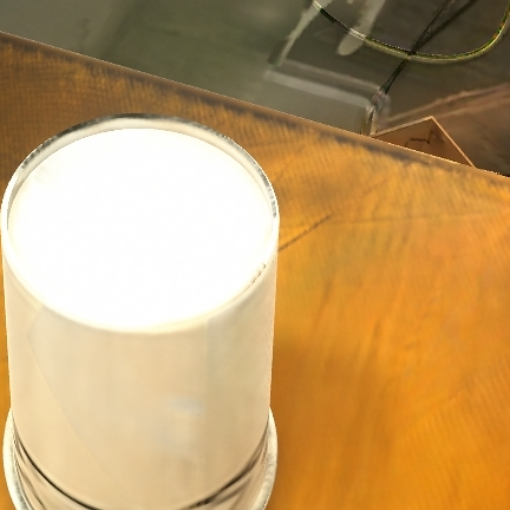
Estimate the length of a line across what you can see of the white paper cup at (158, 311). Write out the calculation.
Real span ≈ 5.0 cm
Opposite edges: (5, 311), (274, 311)
Span in pixels = 274 − 5 = 269 px
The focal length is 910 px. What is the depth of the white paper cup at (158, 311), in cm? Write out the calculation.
Depth = focal length × real span / span in pixels = 910 × 5.0 / 269 = 16.9 cm
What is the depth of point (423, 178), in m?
0.30
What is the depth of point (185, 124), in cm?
18.0
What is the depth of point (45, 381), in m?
0.17
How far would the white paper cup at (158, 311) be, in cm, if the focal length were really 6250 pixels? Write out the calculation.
Depth = focal length × real span / span in pixels = 6250 × 5.0 / 269 = 116.2 cm
